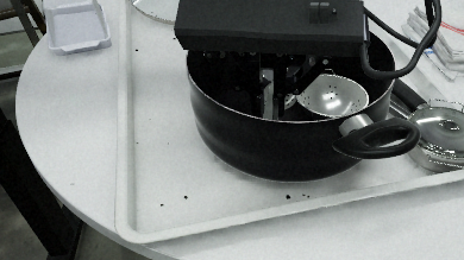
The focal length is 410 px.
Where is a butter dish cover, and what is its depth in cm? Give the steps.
Location: (83, 11)
Opposite edges: (45, 15), (97, 2)
Span in pixels = √((97 − 45)² + (15 − 2)²) = 54 px
Physical span ≈ 8.4 cm
Depth = focal length × physical span / span in pixels = 410 × 8.4 / 54 = 63.8 cm
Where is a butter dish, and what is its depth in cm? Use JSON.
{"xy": [69, 48], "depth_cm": 66.0}
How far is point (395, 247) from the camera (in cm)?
42.2
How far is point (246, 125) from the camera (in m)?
0.41
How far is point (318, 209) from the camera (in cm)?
45.6
